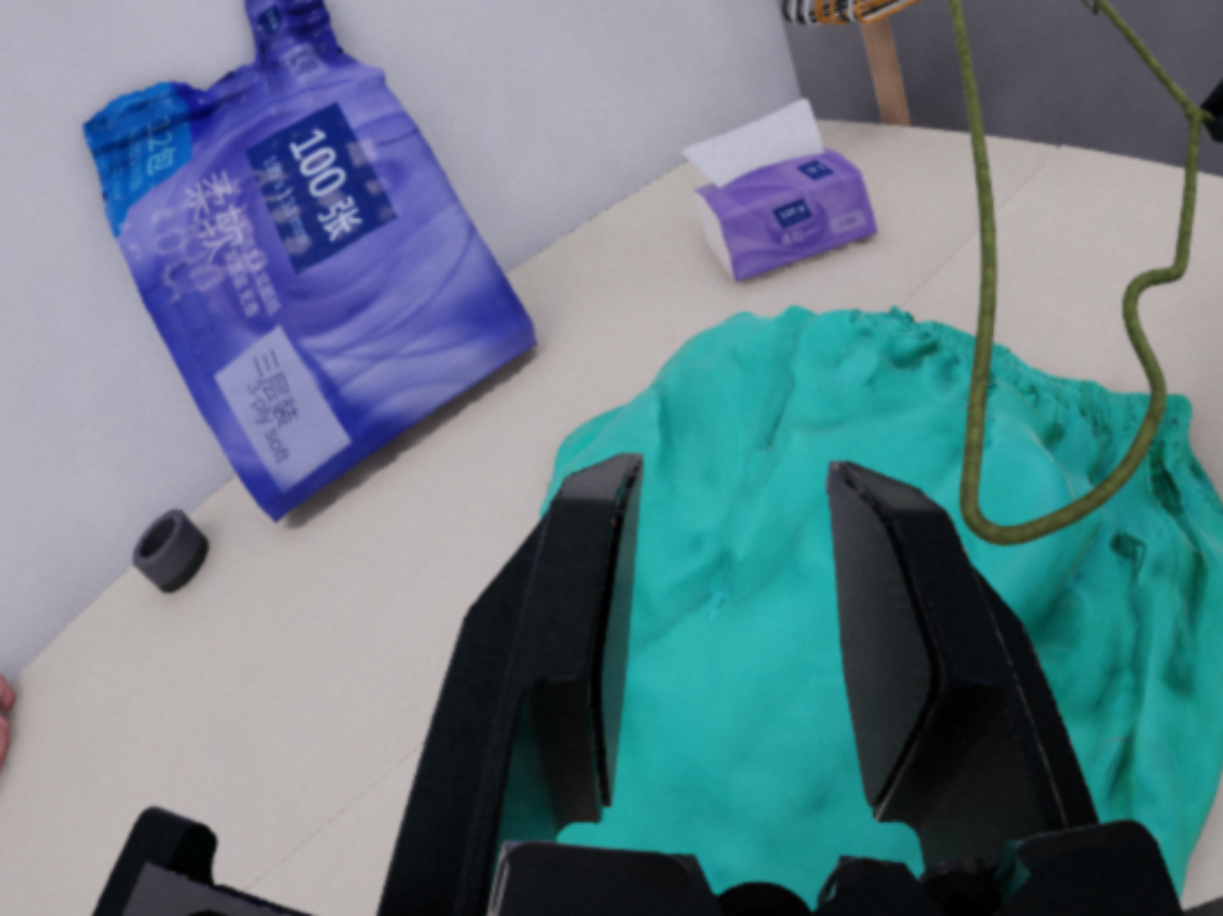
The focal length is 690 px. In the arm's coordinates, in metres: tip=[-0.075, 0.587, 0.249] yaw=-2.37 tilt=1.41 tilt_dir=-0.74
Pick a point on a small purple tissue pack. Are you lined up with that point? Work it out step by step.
Small purple tissue pack: pixel (778, 201)
Spot straight below the gripper: (842, 798)
Error right in the picture ≈ 0.009 m (measured in the arm's xy plane; from this camera angle, the point appears left of the landing spot)
Error up in the picture ≈ 0.403 m
Picture right, in the arm's axes = (cos(yaw), sin(yaw)) = (cos(-2.37), sin(-2.37)) = (-0.717, -0.697)
Picture up, in the arm's axes = (-sin(yaw), cos(yaw)) = (0.697, -0.717)
Move = error right · picture right + error up · picture up = 0.009 · (-0.717, -0.697) + 0.403 · (0.697, -0.717) = (0.274, -0.295) m
New position = tip + move = (-0.075, 0.587) + (0.274, -0.295) = (0.199, 0.292) m
Distance to move = √(0.274² + (-0.295)²) = 0.403 m
Lined up (within 0.02 m)? 0.403 ≥ 0.02, so no
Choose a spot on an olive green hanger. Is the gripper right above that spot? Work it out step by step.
Olive green hanger: pixel (1074, 511)
Spot straight below the gripper: (842, 798)
Error right in the picture ≈ 0.064 m
Error up in the picture ≈ 0.010 m
Picture right, in the arm's axes = (cos(yaw), sin(yaw)) = (cos(-2.37), sin(-2.37)) = (-0.717, -0.697)
Picture up, in the arm's axes = (-sin(yaw), cos(yaw)) = (0.697, -0.717)
Move = error right · picture right + error up · picture up = 0.064 · (-0.717, -0.697) + 0.010 · (0.697, -0.717) = (-0.039, -0.052) m
New position = tip + move = (-0.075, 0.587) + (-0.039, -0.052) = (-0.114, 0.535) m
Distance to move = √((-0.039)² + (-0.052)²) = 0.065 m
Lined up (within 0.02 m)? 0.065 ≥ 0.02, so no
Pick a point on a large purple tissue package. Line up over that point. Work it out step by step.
Large purple tissue package: pixel (275, 277)
Spot straight below the gripper: (842, 798)
Error right in the picture ≈ -0.320 m
Error up in the picture ≈ 0.281 m
Picture right, in the arm's axes = (cos(yaw), sin(yaw)) = (cos(-2.37), sin(-2.37)) = (-0.717, -0.697)
Picture up, in the arm's axes = (-sin(yaw), cos(yaw)) = (0.697, -0.717)
Move = error right · picture right + error up · picture up = -0.320 · (-0.717, -0.697) + 0.281 · (0.697, -0.717) = (0.425, 0.022) m
New position = tip + move = (-0.075, 0.587) + (0.425, 0.022) = (0.350, 0.609) m
Distance to move = √(0.425² + 0.022²) = 0.426 m
Already lined up (within 0.02 m)? 0.426 ≥ 0.02, so no
